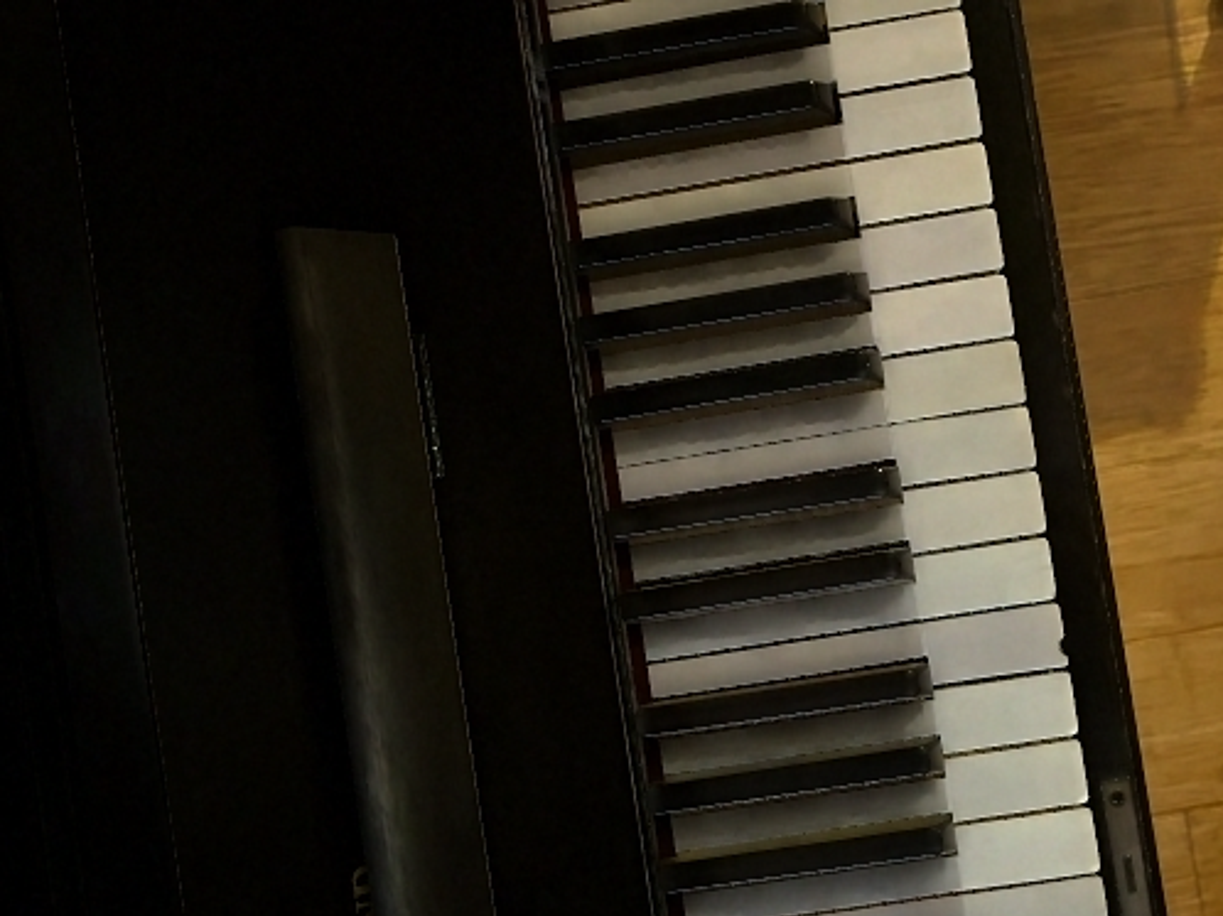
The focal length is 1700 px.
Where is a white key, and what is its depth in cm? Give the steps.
Location: (973, 723)
Opposite edges: (660, 761), (1072, 702)
Apparent size = sqrt((1072 - 660)^2 + (761 - 702)^2) = 416 px
Physical size ≈ 14.5 cm
Distance = focal length * physical size / apparent size = 1700 * 14.5 / 416 = 59.3 cm
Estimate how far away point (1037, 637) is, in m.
0.591
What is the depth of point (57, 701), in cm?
36.9
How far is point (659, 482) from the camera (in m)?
0.602
